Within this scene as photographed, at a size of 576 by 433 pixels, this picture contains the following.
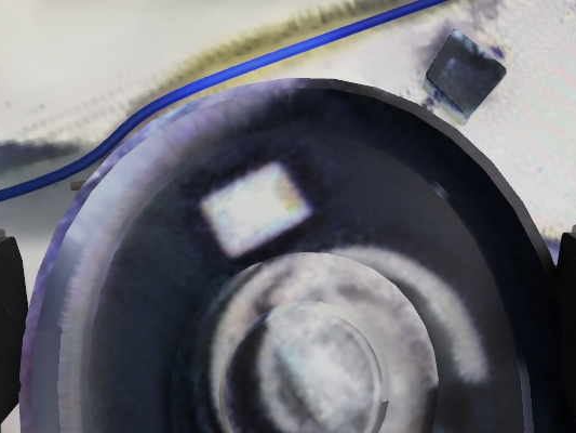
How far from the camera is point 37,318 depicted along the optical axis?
0.080 metres

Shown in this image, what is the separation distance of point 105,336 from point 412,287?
0.049 meters

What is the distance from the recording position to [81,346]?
0.275 feet

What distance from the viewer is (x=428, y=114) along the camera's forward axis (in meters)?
0.084

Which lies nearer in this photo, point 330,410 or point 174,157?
point 330,410

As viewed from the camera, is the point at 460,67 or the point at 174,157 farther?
the point at 460,67

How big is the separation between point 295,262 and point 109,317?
0.032 meters

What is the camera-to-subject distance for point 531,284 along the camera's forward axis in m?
0.080

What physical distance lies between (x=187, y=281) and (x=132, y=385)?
0.018 meters

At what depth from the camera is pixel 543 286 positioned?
0.257ft

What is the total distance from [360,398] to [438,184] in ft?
0.121

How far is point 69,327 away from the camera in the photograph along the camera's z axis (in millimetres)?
84

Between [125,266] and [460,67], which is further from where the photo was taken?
[460,67]

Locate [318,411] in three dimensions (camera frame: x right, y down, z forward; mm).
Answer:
(4, 25, 69)

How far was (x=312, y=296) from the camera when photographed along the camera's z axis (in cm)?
7.6

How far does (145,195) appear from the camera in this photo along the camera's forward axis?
3.49 inches

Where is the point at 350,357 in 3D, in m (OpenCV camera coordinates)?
(0.008, 0.019, 0.070)
